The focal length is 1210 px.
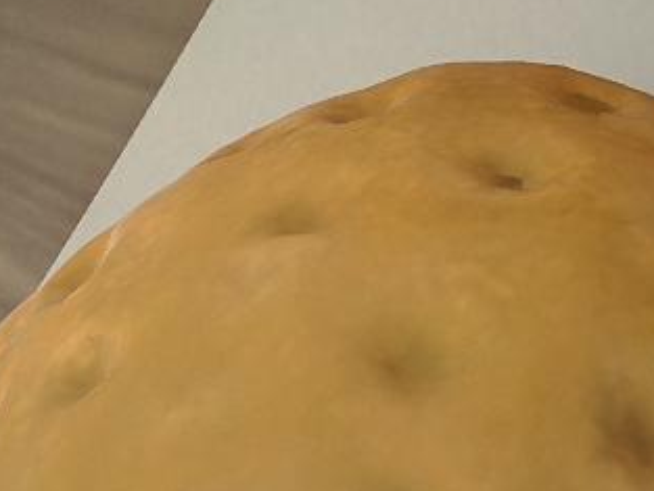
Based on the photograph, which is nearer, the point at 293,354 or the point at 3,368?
the point at 293,354

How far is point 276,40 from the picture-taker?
0.195 meters

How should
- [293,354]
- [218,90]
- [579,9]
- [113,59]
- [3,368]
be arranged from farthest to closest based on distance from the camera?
[113,59] → [218,90] → [579,9] → [3,368] → [293,354]

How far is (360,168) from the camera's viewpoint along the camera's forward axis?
0.082 metres

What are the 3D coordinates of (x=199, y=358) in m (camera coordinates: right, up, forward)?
(-0.008, -0.007, 0.075)

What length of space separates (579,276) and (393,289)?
11mm

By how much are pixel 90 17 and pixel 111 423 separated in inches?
7.42

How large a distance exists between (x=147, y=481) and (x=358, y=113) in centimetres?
3.7

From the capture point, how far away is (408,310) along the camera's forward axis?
7.2 centimetres

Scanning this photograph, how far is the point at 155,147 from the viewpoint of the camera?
21.3 cm

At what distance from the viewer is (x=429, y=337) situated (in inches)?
2.81

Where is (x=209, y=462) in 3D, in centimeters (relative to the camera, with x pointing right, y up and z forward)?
(-0.7, -1.3, 7.0)

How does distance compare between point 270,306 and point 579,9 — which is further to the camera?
point 579,9

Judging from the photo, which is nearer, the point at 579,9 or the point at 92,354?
the point at 92,354

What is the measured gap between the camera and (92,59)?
0.816 ft

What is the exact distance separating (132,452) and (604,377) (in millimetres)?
28

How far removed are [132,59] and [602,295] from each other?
183mm

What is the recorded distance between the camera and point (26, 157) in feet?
0.854

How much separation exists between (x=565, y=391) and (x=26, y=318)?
0.048 metres

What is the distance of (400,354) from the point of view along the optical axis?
71mm

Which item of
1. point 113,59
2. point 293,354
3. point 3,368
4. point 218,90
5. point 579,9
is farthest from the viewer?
point 113,59

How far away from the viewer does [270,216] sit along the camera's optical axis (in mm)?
83

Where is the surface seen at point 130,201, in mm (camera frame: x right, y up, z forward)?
(-35, 8, 216)
